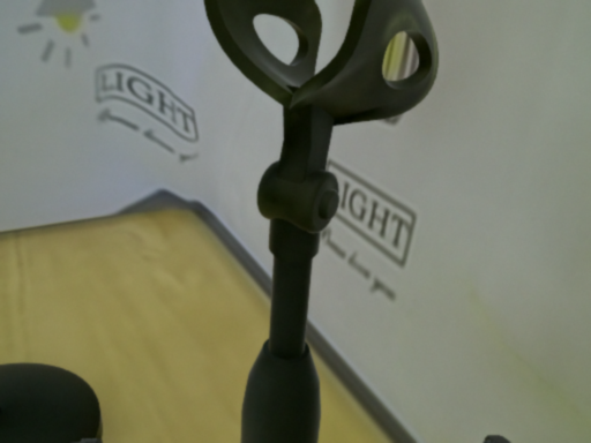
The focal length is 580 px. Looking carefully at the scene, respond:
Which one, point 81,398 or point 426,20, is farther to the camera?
point 81,398

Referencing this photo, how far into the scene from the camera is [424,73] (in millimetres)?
149

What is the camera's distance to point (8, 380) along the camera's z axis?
13.36 inches

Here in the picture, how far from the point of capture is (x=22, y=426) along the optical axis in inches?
12.06

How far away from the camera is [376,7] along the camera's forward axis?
4.35 inches

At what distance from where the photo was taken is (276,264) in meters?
0.152

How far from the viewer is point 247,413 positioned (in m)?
0.170

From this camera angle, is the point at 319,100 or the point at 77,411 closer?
the point at 319,100

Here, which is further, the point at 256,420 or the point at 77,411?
the point at 77,411

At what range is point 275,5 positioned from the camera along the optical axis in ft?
0.478

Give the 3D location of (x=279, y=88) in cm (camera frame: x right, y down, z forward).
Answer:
(-0.4, -3.0, 13.1)

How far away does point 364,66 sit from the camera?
122 mm

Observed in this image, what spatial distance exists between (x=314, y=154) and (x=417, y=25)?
38 millimetres

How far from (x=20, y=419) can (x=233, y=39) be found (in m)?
0.269

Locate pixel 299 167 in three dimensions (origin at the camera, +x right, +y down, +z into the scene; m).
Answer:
(0.001, -0.013, 0.139)

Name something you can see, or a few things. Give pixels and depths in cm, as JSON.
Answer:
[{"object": "black microphone stand", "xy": [339, 91], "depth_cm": 12.8}]

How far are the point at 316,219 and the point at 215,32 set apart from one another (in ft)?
0.162

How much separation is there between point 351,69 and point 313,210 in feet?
0.115
